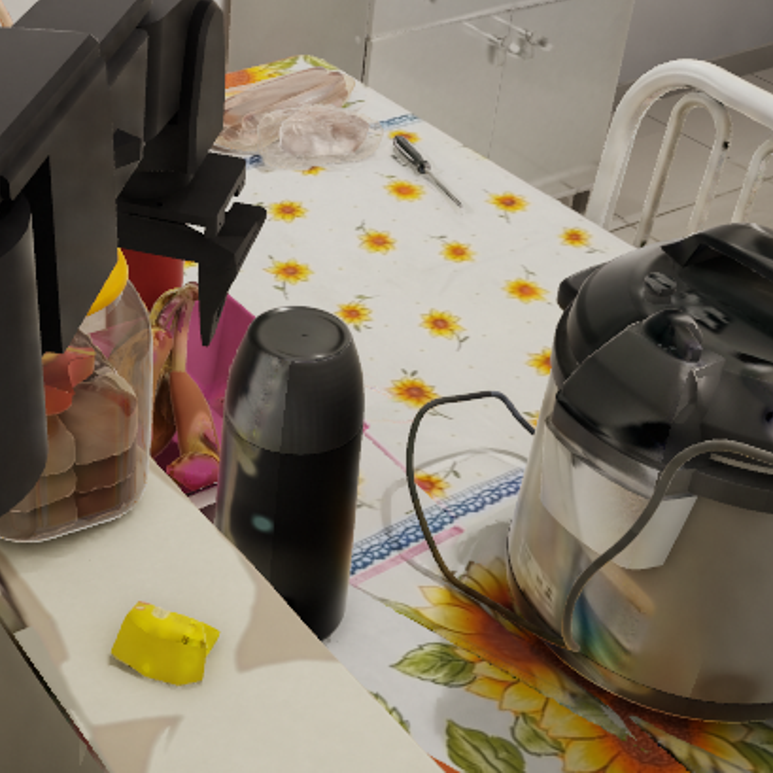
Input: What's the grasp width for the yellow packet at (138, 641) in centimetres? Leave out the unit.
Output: 5.5
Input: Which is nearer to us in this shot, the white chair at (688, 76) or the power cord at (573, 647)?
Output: power cord
